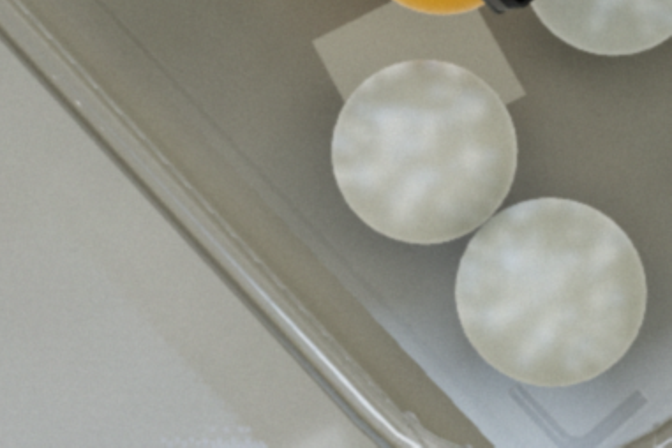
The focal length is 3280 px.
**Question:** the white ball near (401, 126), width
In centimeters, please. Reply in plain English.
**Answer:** Best guess: 4.0 centimeters.

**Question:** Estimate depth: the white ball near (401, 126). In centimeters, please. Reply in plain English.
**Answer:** Approximately 70.6 centimeters.

